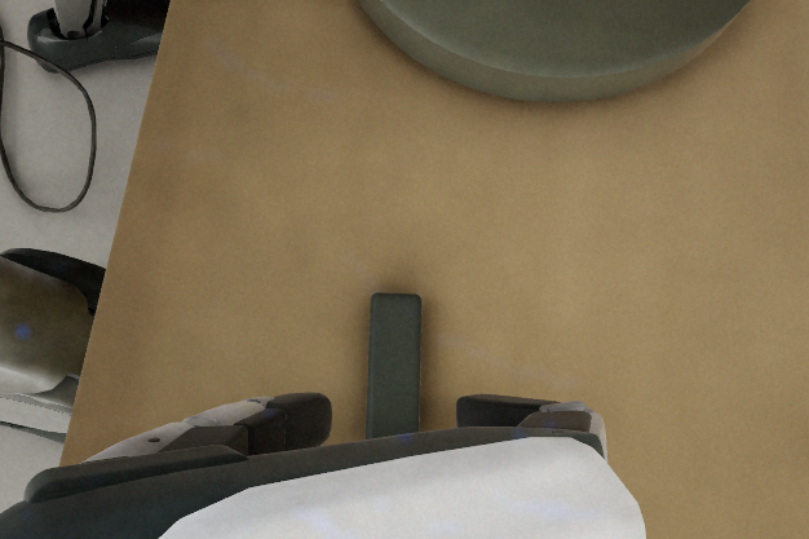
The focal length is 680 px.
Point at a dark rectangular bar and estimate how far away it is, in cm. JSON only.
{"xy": [394, 345], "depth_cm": 25.7}
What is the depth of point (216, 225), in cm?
27.7
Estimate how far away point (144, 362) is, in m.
0.262
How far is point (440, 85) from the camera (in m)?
0.296
